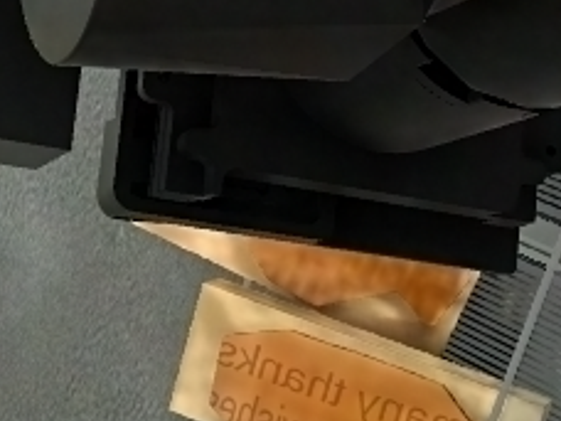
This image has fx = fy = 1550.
1. Please tell me the depth of the spot at pixel <212, 247> as seen from the camera.
A: 37 cm
B: 58 cm
B
2. Which has more distance from the camera: the spot at pixel <52, 136> or the spot at pixel <333, 112>?
A: the spot at pixel <333, 112>
B: the spot at pixel <52, 136>
A
3. Depth check: which is nearer the camera, the spot at pixel <370, 372> or the spot at pixel <143, 25>?
A: the spot at pixel <143, 25>
B: the spot at pixel <370, 372>
A
4. whats closer to the camera the spot at pixel <375, 345> or the spot at pixel <375, 212>
A: the spot at pixel <375, 345>
B: the spot at pixel <375, 212>
B
5. The spot at pixel <212, 247> to the spot at pixel <375, 345>, how far?
A: 14 cm
B: 7 cm
C: 26 cm
B
6. How far does the spot at pixel <375, 212> sit from the spot at pixel <370, 372>?
A: 22 cm
B: 43 cm
A
